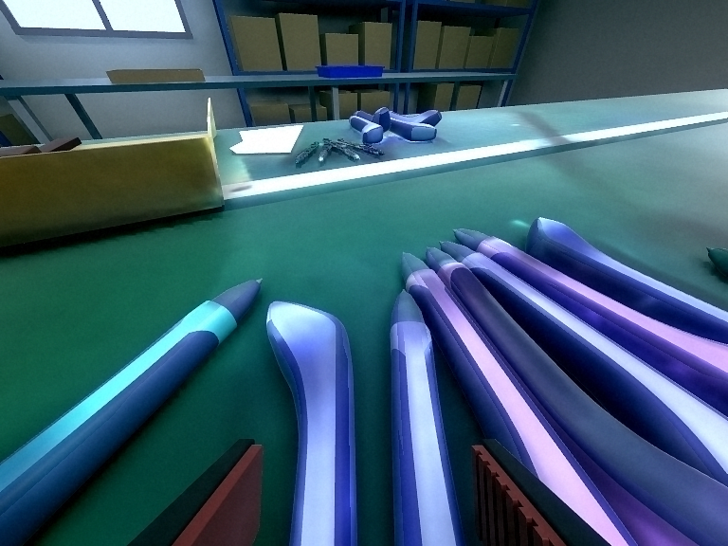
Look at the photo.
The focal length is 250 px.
**Question:** Tell me the distance between the cardboard tray seen at 62,190 and the purple pen seen at 416,472.
**Answer:** 279 millimeters

**Question:** Which one's nearer, the spot at 56,147 or the blue pen seen at 146,382?
**Answer:** the blue pen seen at 146,382

**Question:** What depth does the camera see the spot at 49,164 at?
**Answer:** 167 millimeters

**Question:** Need the farther of the cardboard tray seen at 62,190 and the spot at 660,509 from the camera.
**Answer:** the cardboard tray seen at 62,190

